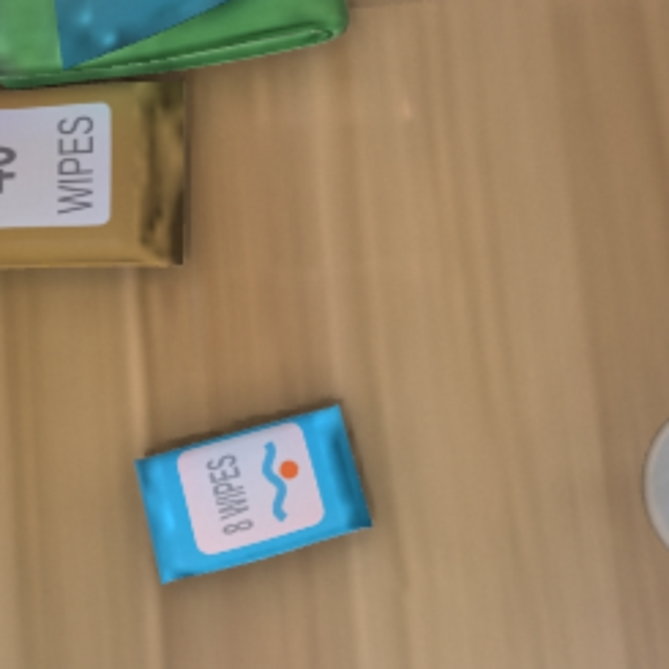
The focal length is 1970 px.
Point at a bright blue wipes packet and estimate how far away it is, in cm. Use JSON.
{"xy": [230, 503], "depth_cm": 76.7}
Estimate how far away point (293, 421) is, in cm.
77.1
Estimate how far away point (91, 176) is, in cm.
78.9
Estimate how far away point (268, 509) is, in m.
0.77
